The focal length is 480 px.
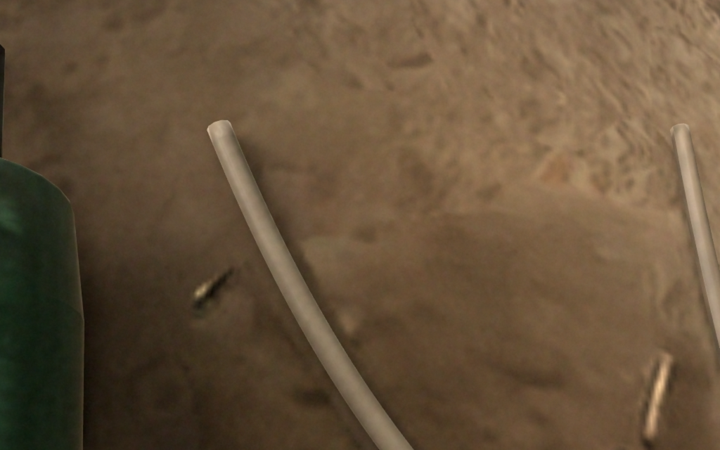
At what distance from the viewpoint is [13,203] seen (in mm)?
103

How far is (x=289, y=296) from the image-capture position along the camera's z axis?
148mm

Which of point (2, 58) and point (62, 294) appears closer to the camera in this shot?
point (62, 294)

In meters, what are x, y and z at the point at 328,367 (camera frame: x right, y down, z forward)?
(-0.009, 0.043, 0.145)

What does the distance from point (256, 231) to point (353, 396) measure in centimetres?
5.8

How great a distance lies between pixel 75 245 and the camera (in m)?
0.122

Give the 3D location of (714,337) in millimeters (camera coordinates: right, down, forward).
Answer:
(139, 44, 190)

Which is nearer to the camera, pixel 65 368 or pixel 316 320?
pixel 65 368

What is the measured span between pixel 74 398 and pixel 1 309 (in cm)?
2.4

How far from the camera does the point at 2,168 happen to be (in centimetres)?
10.5

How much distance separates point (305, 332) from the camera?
0.485 ft

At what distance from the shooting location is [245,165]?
157mm

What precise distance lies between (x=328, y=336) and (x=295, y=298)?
15 mm

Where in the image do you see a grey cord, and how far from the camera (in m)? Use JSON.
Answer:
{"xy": [296, 299], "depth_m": 0.148}

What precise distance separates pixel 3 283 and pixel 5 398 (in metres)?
0.022

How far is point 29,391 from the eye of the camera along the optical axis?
0.089 meters

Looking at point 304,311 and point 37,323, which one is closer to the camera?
point 37,323

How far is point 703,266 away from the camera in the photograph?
0.194m
